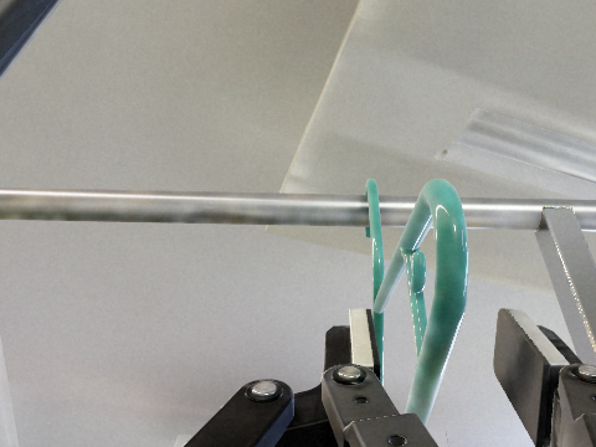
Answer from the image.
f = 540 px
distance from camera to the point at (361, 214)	41 cm
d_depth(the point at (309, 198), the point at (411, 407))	23 cm
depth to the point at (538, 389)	13 cm
